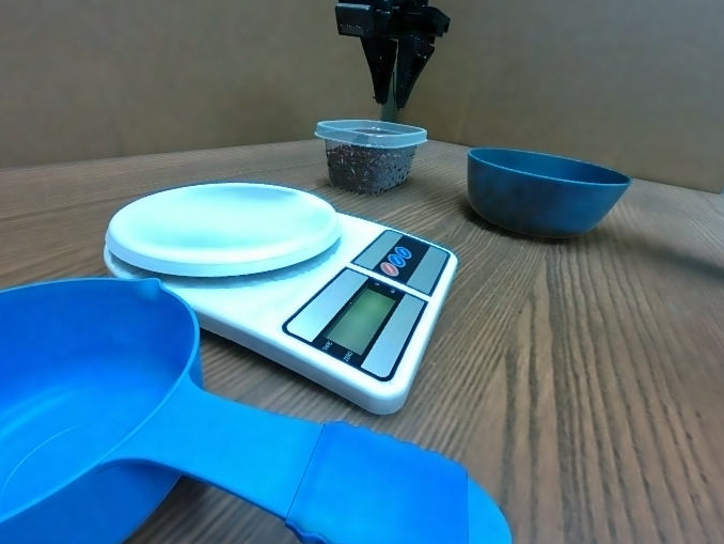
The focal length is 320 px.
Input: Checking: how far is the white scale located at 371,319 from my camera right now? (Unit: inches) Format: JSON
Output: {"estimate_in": 6.7}
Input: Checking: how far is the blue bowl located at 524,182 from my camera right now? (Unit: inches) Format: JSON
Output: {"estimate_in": 11.4}
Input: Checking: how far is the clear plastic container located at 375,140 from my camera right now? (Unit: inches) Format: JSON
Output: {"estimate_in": 14.0}
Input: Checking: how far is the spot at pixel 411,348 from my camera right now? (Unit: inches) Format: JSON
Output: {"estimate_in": 6.1}
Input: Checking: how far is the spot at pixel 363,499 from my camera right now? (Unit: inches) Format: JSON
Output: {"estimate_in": 2.8}
